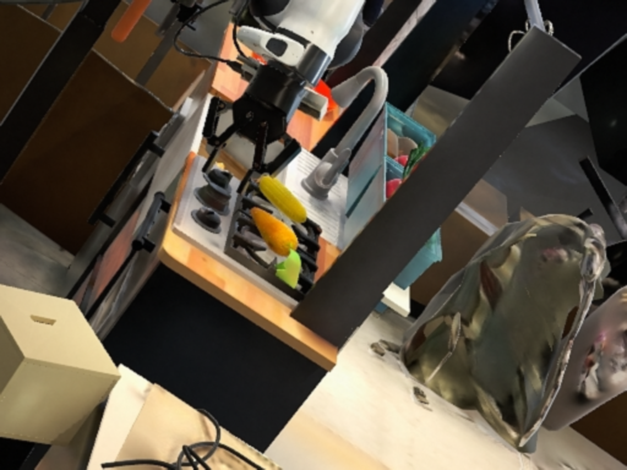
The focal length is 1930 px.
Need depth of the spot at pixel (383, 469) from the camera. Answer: 12.6 ft, roughly.
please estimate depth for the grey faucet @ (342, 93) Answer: 10.1 ft or so.
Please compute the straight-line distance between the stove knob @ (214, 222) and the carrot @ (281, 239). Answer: About 0.3 ft apart.
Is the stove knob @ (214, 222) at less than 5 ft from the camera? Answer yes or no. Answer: No.
